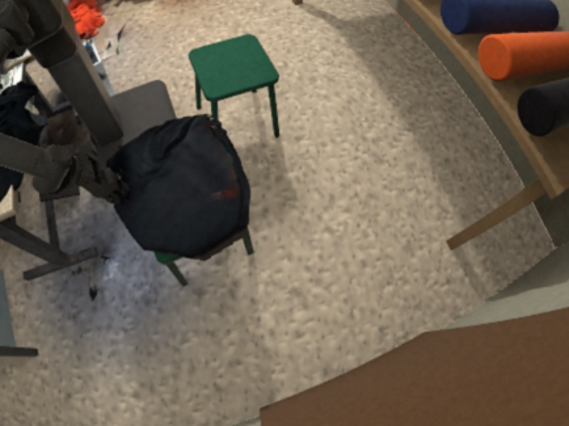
Q1. How far is the spot at <539, 62> to the dark fabric seen at <247, 193> (mm)?
A1. 1198 mm.

Q2. I need the actual distance from the spot at <96, 189> to the spot at <3, 113>, not the on-screen one. Answer in mm.
A2. 509 mm.

Q3. the depth at the dark fabric seen at <247, 193> (mm)?
A3. 1161 mm.

Q4. Figure out the depth difference between the spot at <157, 118> and the closer spot at <532, 366>
Answer in mm.
A4. 1040 mm.

Q5. Work out how far the spot at <157, 118> is from the spot at <489, 346>. Answer in mm.
A5. 1626 mm.

